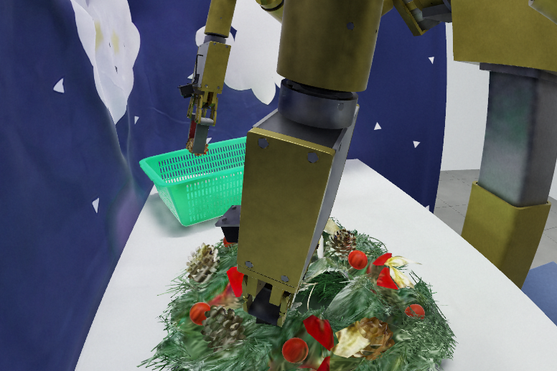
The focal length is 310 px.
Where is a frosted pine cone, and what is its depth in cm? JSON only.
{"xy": [202, 260], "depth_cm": 34.4}
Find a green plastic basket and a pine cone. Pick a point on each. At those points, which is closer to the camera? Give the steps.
Green plastic basket: at (176, 191), depth ≈ 55.5 cm
Pine cone: at (217, 327), depth ≈ 26.5 cm
Depths: 26.5 < 55.5
Closer to the camera: pine cone
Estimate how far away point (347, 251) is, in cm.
37.3
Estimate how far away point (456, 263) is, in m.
0.427
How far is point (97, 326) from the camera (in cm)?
36.8
